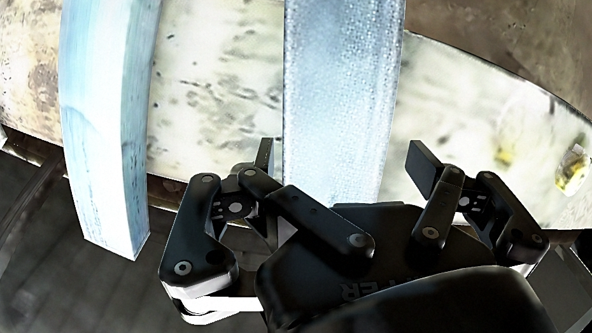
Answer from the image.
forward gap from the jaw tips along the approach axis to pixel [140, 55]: 3 cm
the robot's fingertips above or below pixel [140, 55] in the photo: below
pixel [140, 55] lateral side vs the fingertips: left
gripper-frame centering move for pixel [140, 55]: left by 15 cm, up by 6 cm
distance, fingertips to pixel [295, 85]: 5 cm
